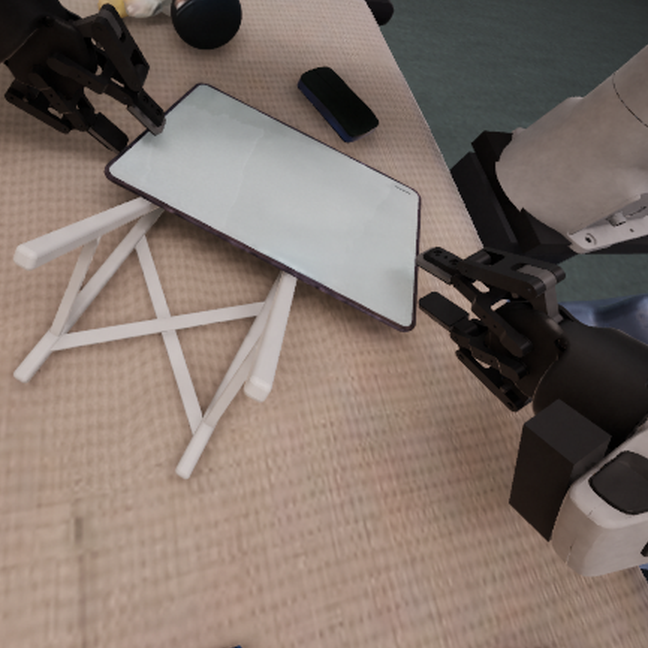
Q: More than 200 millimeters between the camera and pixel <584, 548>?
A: yes
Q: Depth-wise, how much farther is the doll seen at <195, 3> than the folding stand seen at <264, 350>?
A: about 168 millimeters
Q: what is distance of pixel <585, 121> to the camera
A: about 492 millimeters
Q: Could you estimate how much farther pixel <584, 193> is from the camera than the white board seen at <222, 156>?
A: about 128 millimeters
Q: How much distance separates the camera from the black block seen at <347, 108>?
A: about 516 millimeters
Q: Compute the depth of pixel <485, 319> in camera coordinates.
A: about 343 millimeters
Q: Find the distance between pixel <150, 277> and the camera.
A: about 362 millimeters
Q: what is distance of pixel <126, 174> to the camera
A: about 329 millimeters
